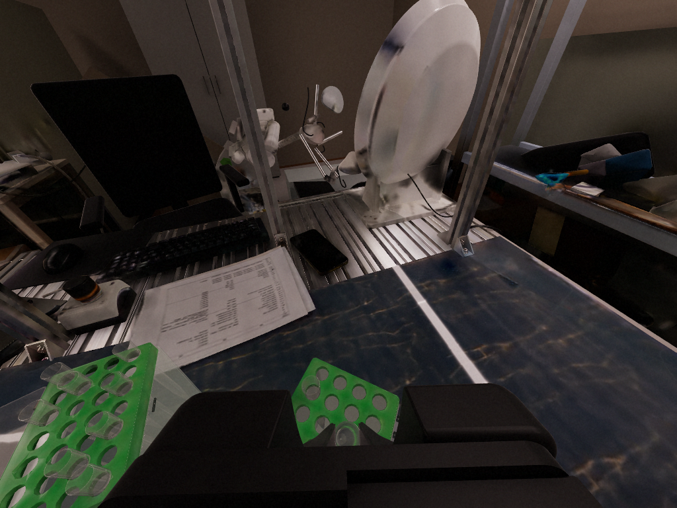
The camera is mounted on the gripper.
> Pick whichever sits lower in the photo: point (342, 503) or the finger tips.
point (342, 503)
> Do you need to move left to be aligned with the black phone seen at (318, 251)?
yep
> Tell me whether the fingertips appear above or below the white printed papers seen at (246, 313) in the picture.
below
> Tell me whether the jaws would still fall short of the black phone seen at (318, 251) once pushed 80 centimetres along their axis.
nope
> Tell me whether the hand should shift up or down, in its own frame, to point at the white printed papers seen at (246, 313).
down
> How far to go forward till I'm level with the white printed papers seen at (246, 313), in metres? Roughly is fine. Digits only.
0.28
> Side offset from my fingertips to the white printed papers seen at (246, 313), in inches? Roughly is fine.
7 left
